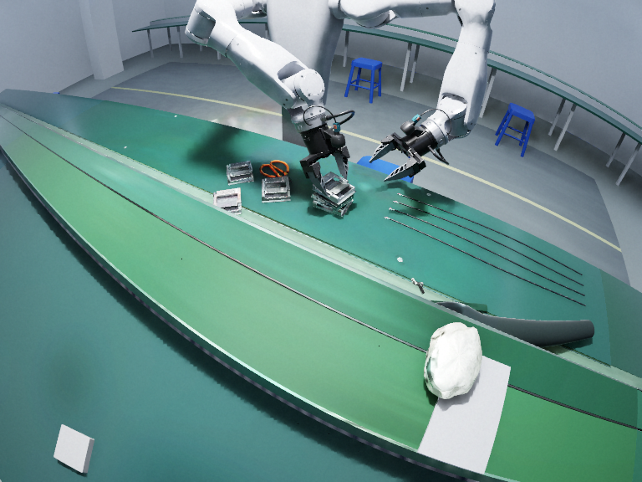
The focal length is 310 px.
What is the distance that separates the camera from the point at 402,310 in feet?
1.601

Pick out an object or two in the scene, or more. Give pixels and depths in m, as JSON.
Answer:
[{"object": "green conveyor belt", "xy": [521, 356], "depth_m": 0.424}]

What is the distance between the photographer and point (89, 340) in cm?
48.3

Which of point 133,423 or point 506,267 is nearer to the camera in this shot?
point 133,423

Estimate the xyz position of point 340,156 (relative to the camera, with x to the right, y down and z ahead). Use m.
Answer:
(0.049, -0.211, 0.742)

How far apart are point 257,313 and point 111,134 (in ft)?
3.858

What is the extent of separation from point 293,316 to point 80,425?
1.516ft

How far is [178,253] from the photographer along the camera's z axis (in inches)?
21.41

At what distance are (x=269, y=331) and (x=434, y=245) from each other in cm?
45.7

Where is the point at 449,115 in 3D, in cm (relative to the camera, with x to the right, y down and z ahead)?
(31.1, -30.5, 65.7)

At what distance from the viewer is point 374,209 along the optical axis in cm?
78.8

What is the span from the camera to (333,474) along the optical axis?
1.230 feet

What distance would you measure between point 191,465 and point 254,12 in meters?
1.125

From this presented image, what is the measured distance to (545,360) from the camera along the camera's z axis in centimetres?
41.5

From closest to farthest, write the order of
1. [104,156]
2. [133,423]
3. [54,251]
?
1. [133,423]
2. [54,251]
3. [104,156]

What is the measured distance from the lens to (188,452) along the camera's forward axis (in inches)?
14.84

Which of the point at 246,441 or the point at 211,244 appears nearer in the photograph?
the point at 246,441

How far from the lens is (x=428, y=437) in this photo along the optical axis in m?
0.336
